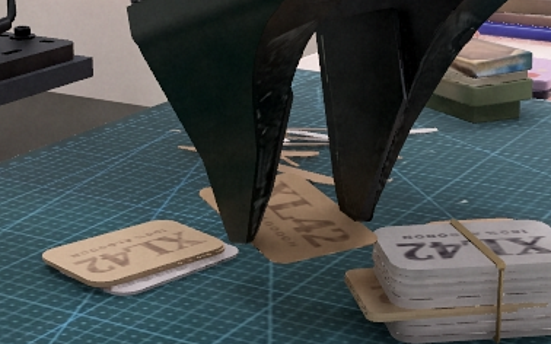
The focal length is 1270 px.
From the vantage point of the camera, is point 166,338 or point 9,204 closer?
point 166,338

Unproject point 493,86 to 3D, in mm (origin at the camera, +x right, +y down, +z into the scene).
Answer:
(110, -43, 639)

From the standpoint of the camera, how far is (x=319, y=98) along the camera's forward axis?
0.699 meters

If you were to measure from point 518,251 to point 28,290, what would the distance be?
0.545ft

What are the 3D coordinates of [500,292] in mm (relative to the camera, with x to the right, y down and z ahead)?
(69, 37, 390)

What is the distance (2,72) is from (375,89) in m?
0.362

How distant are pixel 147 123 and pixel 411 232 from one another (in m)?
0.259

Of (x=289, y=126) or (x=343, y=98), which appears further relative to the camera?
(x=289, y=126)

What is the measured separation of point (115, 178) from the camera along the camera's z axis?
55.8cm

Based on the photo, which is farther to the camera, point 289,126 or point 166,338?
point 289,126

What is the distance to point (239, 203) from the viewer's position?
1.292ft

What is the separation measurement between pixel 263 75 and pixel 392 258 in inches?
3.16

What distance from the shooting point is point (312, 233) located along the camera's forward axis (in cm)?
41.3

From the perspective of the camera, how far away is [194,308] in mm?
422

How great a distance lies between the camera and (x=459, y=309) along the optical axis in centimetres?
39.2

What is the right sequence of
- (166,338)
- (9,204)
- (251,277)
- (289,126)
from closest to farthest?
(166,338)
(251,277)
(9,204)
(289,126)

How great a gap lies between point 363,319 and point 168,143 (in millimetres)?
223

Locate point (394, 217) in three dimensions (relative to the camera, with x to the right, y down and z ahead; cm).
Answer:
(4.8, 1.8, 50.9)

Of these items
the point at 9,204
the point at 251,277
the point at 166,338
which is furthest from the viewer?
the point at 9,204

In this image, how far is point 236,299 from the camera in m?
0.429

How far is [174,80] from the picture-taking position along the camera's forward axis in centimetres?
39.0

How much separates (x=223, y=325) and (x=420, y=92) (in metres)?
0.098

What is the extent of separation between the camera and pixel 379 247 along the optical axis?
0.407 metres
